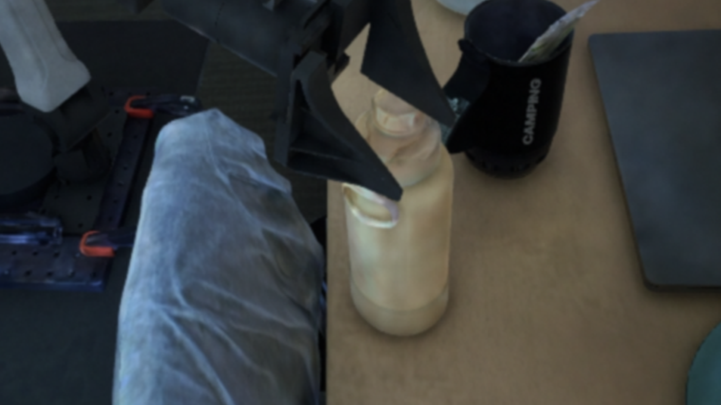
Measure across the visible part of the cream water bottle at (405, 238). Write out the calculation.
Physical size: about 8.7 cm
Opposite edges: (348, 236), (449, 240)
Apparent size = sqrt((449 - 348)^2 + (240 - 236)^2) = 101 px
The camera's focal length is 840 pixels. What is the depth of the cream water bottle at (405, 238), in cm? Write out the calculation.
Depth = focal length * physical size / apparent size = 840 * 8.7 / 101 = 72.4 cm
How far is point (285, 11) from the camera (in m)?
0.534
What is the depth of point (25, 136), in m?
1.034
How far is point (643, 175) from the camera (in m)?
0.860
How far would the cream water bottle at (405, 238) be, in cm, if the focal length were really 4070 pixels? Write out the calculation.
Depth = focal length * physical size / apparent size = 4070 * 8.7 / 101 = 350.6 cm
